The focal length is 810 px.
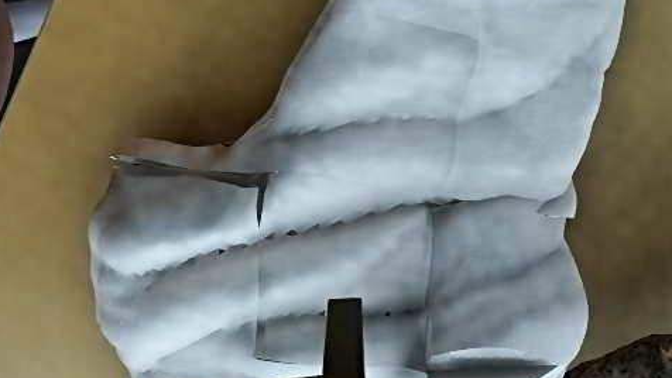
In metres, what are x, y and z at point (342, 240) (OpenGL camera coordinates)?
(0.002, -0.019, -0.305)

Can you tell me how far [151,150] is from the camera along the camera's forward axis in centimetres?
32.0

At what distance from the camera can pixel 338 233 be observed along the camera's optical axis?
308 millimetres

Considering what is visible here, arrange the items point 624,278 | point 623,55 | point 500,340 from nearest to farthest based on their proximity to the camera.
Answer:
1. point 500,340
2. point 623,55
3. point 624,278

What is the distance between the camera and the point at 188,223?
30.1 centimetres

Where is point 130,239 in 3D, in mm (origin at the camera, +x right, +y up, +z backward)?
(-75, -18, -301)

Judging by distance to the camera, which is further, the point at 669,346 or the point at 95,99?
the point at 95,99

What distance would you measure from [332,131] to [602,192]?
5.38 inches

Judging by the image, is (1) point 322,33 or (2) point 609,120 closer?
(1) point 322,33

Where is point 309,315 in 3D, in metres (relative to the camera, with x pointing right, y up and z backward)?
(-0.010, -0.048, -0.305)

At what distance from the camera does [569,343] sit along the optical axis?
292 millimetres

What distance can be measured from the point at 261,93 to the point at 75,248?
0.11 m

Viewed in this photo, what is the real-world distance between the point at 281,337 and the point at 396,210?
2.57 inches

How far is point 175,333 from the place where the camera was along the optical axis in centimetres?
31.3

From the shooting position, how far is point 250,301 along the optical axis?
0.989ft

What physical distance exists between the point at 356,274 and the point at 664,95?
0.16 meters

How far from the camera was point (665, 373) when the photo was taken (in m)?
0.30

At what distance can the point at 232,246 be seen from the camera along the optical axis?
0.32 m

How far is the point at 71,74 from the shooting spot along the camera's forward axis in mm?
351

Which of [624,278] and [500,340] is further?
[624,278]

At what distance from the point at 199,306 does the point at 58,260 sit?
3.95 inches

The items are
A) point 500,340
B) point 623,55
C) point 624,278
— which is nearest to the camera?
point 500,340

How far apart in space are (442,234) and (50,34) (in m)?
0.18
